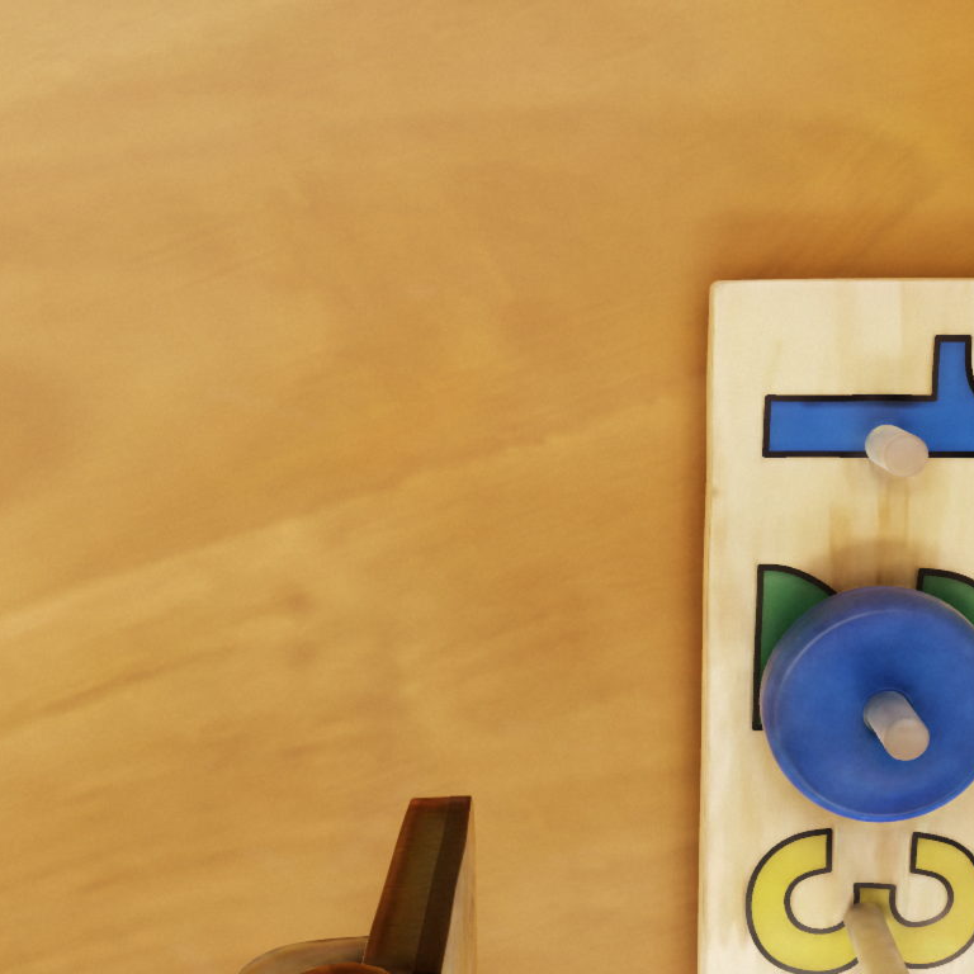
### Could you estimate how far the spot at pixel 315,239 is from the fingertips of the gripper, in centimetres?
About 12.1 centimetres straight-line.

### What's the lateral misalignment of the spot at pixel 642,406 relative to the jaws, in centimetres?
Close to 1.9 centimetres to the left.

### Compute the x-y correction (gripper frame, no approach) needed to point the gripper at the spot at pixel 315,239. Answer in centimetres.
The alignment correction needed for the spot at pixel 315,239 in the gripper frame is 7.2 centimetres to the left and 6.9 centimetres up.

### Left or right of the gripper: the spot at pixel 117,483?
My answer: left.

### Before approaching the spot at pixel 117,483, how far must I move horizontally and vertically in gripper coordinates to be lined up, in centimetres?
It's 10.6 centimetres to the left and 2.9 centimetres up in the gripper's frame.

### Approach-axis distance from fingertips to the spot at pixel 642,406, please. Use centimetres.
The spot at pixel 642,406 is 6.9 centimetres ahead.

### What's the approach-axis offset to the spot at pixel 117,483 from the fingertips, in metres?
0.067 metres or so.

